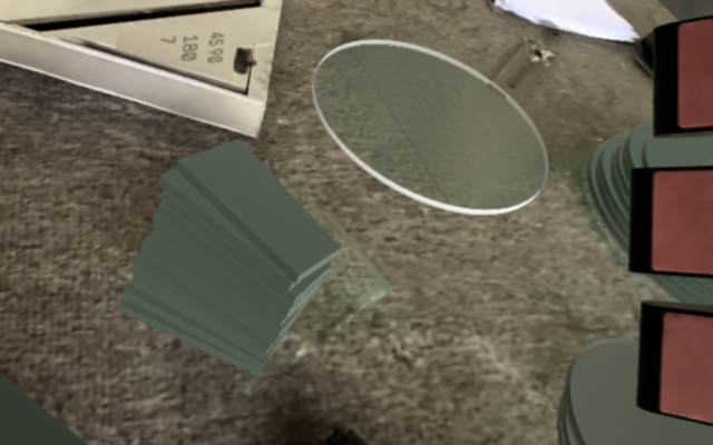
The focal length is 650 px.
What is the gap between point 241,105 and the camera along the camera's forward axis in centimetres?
35.4

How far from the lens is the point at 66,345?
0.824ft

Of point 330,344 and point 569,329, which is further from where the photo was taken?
point 569,329

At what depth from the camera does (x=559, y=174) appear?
1.497 ft

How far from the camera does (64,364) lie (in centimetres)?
24.6

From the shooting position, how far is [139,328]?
26.7cm

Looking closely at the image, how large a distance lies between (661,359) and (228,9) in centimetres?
38.1

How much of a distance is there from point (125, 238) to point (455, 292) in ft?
0.544

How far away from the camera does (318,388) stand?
0.907ft

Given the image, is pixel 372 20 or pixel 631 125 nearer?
pixel 372 20

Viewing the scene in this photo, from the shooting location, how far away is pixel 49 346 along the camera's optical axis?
0.249 m

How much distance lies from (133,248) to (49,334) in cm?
5.4

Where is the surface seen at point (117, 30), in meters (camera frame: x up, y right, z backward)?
(0.110, -0.137, -0.375)

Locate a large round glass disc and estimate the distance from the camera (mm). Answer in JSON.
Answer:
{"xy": [428, 126], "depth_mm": 431}

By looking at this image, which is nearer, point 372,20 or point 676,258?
point 676,258

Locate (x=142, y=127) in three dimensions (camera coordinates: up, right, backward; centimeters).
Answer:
(5.0, -11.3, -34.4)

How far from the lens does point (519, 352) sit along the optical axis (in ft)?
1.085

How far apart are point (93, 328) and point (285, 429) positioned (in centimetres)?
8.6
